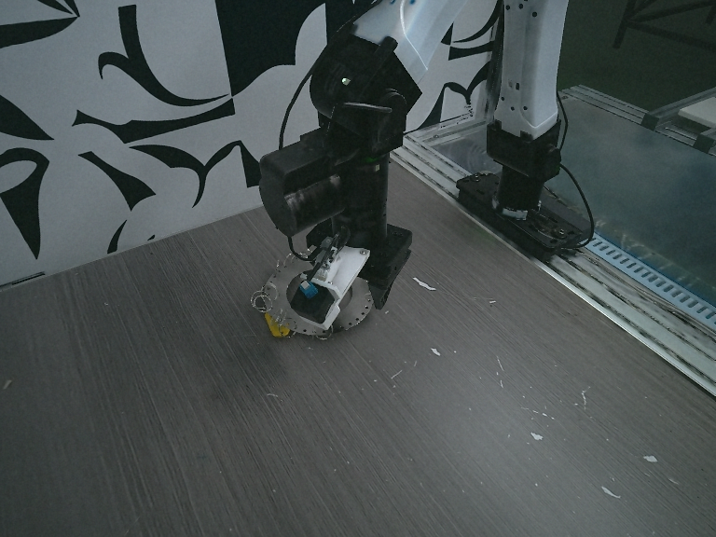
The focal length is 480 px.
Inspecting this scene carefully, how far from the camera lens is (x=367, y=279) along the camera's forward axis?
50.9 centimetres

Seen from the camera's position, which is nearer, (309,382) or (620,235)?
(309,382)

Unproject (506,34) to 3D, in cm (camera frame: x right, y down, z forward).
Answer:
(16.4, -25.7, 52.9)

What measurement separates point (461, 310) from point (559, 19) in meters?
0.342

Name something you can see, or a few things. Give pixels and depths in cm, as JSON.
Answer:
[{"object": "flat metal ring", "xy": [354, 311], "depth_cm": 59.9}]

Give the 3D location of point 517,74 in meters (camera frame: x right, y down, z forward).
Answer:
(0.182, -0.221, 0.546)

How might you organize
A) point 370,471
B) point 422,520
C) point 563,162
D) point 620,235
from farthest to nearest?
point 563,162
point 620,235
point 370,471
point 422,520

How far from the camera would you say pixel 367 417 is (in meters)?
0.495

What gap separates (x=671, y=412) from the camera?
501mm

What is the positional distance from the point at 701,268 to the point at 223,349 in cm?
64.6

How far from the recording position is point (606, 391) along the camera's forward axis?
20.48 inches

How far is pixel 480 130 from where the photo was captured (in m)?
0.983

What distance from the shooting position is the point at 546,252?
667 mm

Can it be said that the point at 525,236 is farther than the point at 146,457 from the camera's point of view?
Yes

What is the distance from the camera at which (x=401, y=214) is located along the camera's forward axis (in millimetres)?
760

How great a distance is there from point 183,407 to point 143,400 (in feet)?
0.150

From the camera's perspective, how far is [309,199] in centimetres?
41.1

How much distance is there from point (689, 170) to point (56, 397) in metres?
1.027
